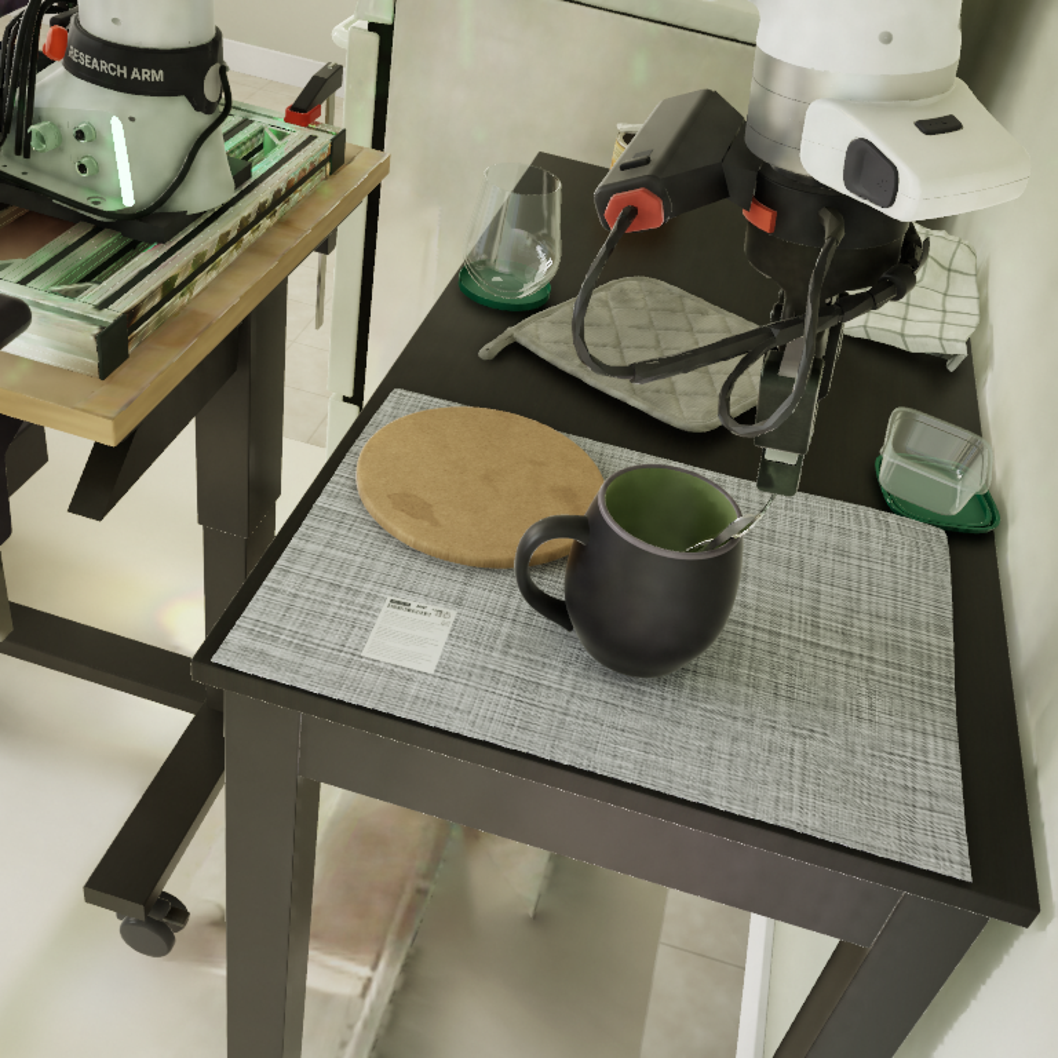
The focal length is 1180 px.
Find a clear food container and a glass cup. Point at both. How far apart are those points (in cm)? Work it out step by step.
Clear food container: pixel (934, 449), depth ≈ 97.4 cm
Glass cup: pixel (511, 267), depth ≈ 105.0 cm
Difference in the image plane ≈ 38.7 cm
Depth difference = 105.0 - 97.4 = 7.6 cm
Straight-line distance = sqrt(difference in the image plane^2 + depth difference^2) = sqrt(38.7^2 + 7.6^2) = 39.4 cm
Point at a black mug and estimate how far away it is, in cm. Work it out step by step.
Position in the image: (639, 594)
Opposite edges: (578, 637), (708, 478)
Size in the image = sqrt((708 - 578)^2 + (637 - 478)^2) = 205 px
True size ≈ 12.6 cm
Distance = focal length * true size / size in the image = 1180 * 12.6 / 205 = 72.5 cm
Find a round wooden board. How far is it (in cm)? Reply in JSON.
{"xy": [524, 466], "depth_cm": 87.9}
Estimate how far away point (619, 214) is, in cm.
52.2
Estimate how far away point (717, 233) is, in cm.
129.3
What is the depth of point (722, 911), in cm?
149.6
